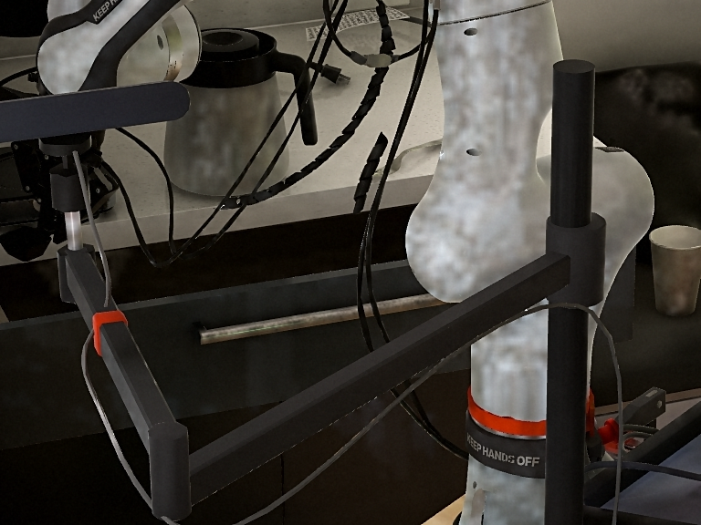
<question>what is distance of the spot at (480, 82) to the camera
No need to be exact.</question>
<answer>2.1 metres</answer>
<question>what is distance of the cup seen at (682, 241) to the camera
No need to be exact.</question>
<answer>3.5 metres</answer>
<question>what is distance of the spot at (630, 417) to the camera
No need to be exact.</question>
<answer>2.5 metres</answer>
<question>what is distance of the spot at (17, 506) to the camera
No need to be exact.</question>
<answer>2.9 metres</answer>
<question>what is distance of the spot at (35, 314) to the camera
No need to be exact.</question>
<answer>2.9 metres</answer>
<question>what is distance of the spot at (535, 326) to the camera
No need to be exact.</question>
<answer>2.1 metres</answer>
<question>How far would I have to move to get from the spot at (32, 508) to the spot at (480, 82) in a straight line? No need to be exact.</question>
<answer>1.1 metres</answer>
